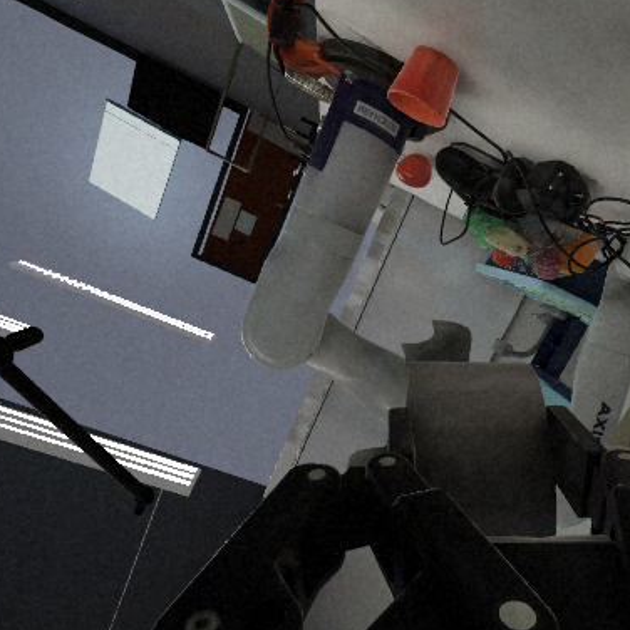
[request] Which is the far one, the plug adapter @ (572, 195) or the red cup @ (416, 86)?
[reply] plug adapter
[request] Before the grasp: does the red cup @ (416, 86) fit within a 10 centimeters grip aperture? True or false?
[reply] True
